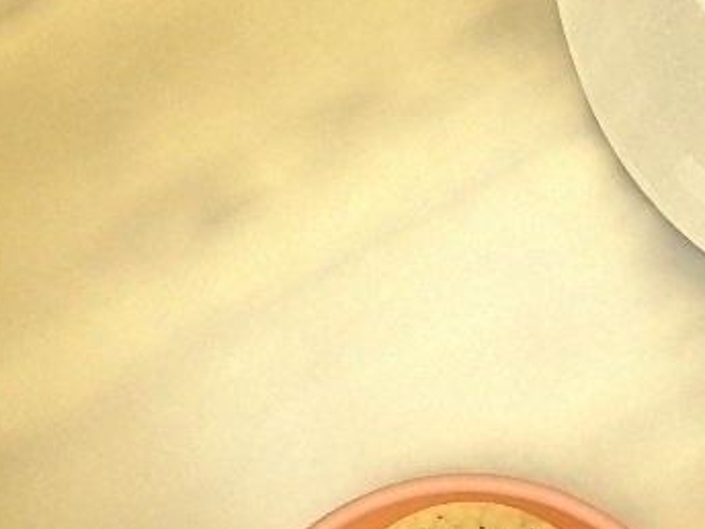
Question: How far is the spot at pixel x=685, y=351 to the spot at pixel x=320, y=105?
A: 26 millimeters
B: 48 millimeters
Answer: B: 48 millimeters

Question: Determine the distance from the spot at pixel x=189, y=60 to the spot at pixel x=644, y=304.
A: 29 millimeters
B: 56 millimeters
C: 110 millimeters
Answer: B: 56 millimeters

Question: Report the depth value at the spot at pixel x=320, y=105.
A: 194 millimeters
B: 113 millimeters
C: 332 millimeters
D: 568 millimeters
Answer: A: 194 millimeters

